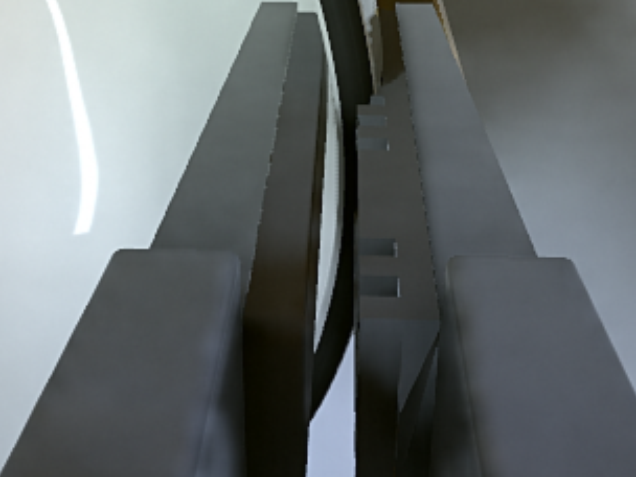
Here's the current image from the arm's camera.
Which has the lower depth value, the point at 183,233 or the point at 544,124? The point at 183,233
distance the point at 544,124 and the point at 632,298 About 5.4 centimeters
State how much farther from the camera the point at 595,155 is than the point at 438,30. About 16.0 centimeters
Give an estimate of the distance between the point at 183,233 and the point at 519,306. About 2.1 centimeters
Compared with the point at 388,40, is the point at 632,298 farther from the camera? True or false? True
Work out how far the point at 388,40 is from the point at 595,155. About 17.4 centimeters
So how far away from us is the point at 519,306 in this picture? About 4.2 centimeters
